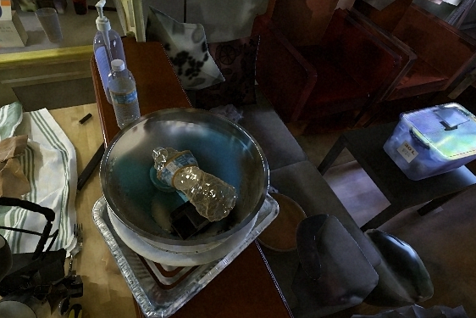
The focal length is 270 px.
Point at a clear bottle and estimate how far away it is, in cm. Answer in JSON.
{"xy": [200, 192], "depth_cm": 40.6}
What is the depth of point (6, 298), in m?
0.43
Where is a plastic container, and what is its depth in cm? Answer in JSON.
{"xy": [458, 142], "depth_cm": 140.9}
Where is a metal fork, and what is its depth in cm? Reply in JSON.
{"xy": [77, 249], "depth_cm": 69.0}
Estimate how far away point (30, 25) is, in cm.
131.6
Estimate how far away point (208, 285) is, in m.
0.53
